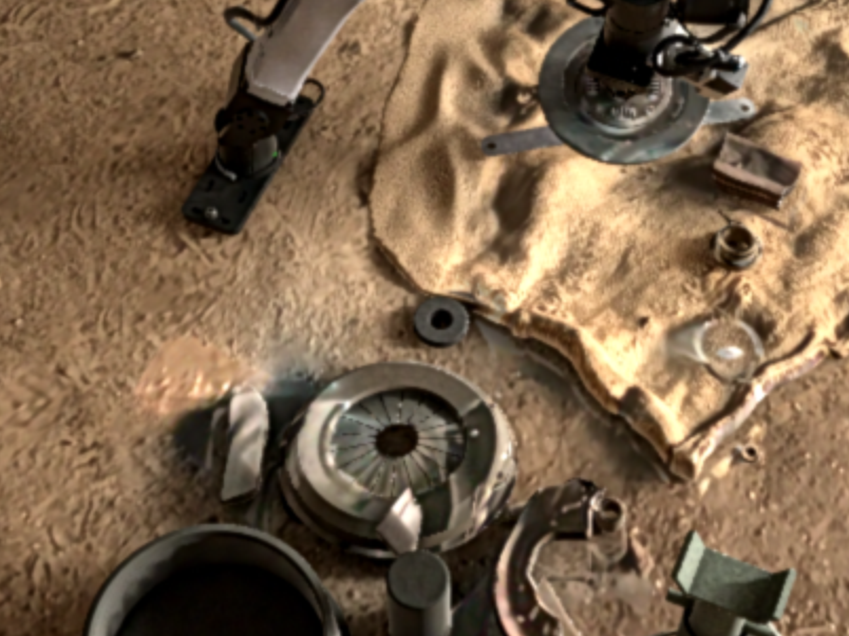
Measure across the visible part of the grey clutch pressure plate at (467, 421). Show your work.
Actual span ≈ 23.0 cm
Edges: (279, 460), (519, 460)
Span in the image = 519 - 279 = 240 px
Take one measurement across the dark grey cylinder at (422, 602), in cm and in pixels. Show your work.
Actual span ≈ 5.5 cm
Edges: (386, 604), (449, 601)
Span in the image = √((449 - 386)² + (604 - 601)²) = 63 px
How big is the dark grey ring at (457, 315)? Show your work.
Actual span ≈ 5.3 cm
Edges: (414, 322), (466, 322)
Span in the image = 466 - 414 = 52 px
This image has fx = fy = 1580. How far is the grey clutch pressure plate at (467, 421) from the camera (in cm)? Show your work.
Depth = focal length × actual span / span in the image = 1580 × 23.0 / 240 = 151.4 cm
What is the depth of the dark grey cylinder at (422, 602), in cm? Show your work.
Depth = focal length × actual span / span in the image = 1580 × 5.5 / 63 = 137.9 cm
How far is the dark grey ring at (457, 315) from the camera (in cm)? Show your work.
Depth = focal length × actual span / span in the image = 1580 × 5.3 / 52 = 161.0 cm
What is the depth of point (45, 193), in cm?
174.6
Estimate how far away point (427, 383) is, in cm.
156.2
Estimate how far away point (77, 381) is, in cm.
162.1
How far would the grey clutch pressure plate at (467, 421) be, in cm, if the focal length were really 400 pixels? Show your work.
Depth = focal length × actual span / span in the image = 400 × 23.0 / 240 = 38.3 cm
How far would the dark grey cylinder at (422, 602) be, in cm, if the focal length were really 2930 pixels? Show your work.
Depth = focal length × actual span / span in the image = 2930 × 5.5 / 63 = 255.8 cm
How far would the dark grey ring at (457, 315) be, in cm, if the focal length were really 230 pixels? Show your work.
Depth = focal length × actual span / span in the image = 230 × 5.3 / 52 = 23.4 cm
